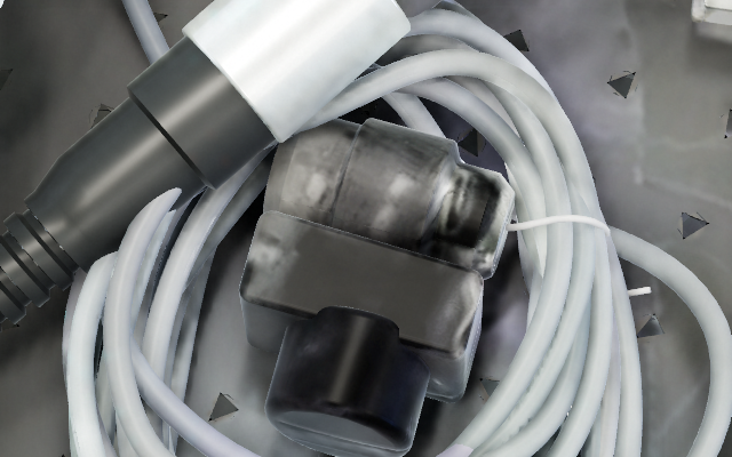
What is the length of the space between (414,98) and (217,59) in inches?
1.95

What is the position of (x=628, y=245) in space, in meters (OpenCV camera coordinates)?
(0.055, 0.003, 0.618)

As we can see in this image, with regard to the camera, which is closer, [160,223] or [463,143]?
[160,223]

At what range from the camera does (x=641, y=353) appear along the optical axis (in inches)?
24.43

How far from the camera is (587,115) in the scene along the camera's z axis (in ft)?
2.102

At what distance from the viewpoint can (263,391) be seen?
2.030ft

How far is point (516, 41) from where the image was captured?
64.8 centimetres

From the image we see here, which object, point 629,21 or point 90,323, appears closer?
point 90,323

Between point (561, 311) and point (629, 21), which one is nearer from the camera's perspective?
point (561, 311)

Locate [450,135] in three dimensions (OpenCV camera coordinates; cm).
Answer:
(1.8, -2.0, 63.9)

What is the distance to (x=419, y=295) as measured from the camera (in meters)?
0.592

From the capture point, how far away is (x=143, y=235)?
1.934ft

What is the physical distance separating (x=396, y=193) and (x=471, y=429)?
0.050 metres

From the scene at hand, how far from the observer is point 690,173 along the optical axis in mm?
635

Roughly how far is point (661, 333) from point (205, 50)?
0.379 ft

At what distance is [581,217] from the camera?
1.980 ft

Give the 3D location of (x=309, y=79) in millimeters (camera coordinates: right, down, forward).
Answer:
(-11, -30, 590)

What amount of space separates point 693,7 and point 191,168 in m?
0.121

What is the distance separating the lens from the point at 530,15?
650mm

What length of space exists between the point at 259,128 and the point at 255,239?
0.075 feet

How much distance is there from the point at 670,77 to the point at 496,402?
3.71 inches
